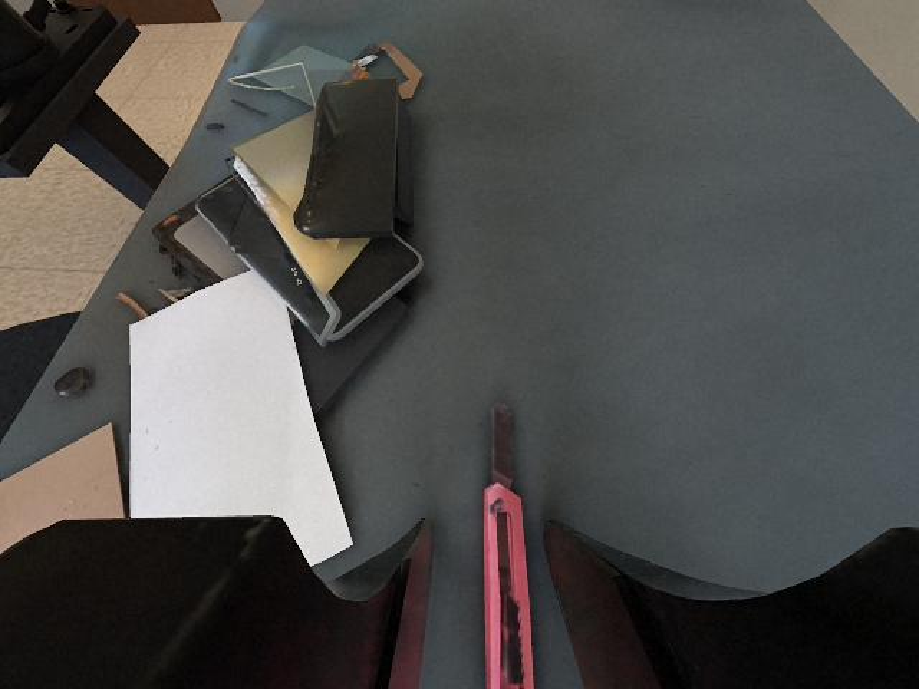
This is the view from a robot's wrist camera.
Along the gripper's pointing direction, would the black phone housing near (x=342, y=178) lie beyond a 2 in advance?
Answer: yes
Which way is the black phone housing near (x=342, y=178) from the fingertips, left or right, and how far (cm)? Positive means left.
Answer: 8.0
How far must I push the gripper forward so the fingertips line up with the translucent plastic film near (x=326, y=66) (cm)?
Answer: 24.5
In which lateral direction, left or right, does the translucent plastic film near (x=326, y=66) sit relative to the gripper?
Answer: left
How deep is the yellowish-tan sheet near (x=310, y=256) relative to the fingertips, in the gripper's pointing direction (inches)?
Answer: 3.2
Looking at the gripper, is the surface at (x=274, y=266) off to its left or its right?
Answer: left
